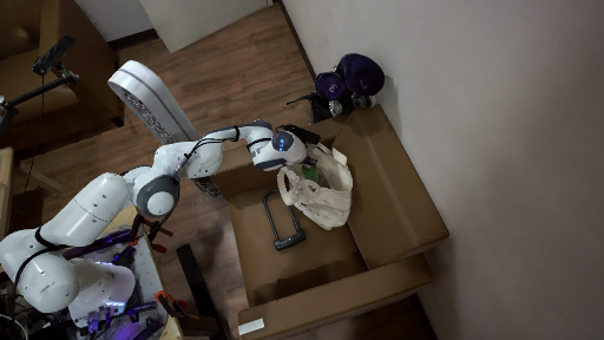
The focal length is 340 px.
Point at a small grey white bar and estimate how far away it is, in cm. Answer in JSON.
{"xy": [244, 329], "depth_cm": 113.8}
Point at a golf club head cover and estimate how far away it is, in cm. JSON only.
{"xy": [327, 84], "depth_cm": 113.2}
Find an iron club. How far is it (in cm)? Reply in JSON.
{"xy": [356, 102], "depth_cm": 132.1}
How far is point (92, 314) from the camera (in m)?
1.08
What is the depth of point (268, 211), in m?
1.55
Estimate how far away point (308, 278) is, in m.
1.42
